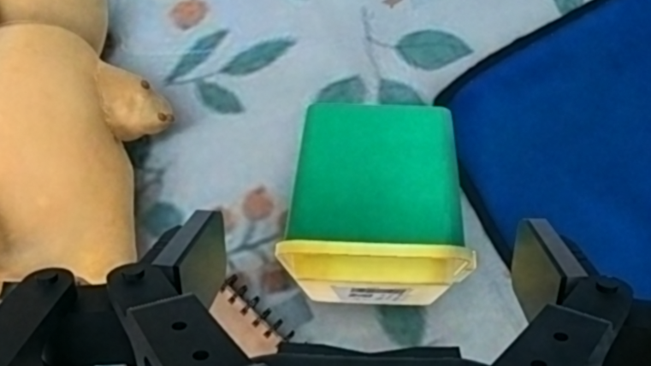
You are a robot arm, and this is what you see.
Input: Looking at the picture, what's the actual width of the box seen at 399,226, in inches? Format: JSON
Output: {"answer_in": 2.5}
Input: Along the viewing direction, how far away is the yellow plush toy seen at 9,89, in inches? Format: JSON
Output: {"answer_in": 8.0}
